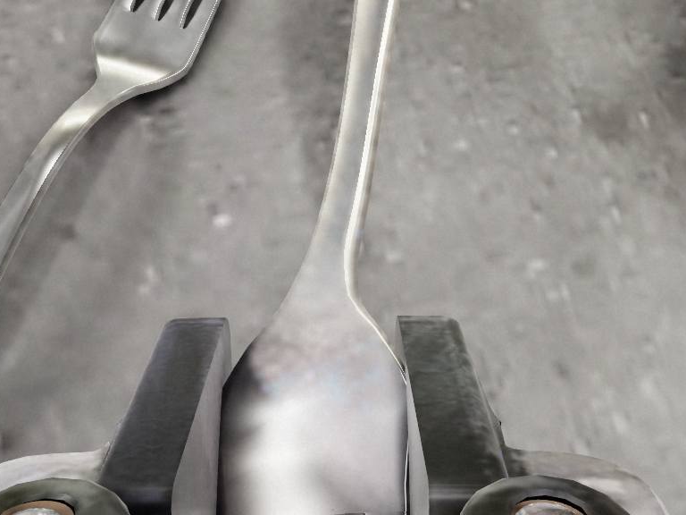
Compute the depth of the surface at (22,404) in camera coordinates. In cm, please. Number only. 16.5
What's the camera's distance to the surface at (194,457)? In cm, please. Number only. 7.6
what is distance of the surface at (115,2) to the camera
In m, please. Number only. 0.198
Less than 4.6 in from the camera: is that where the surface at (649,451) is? no
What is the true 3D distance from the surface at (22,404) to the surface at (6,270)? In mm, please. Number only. 28
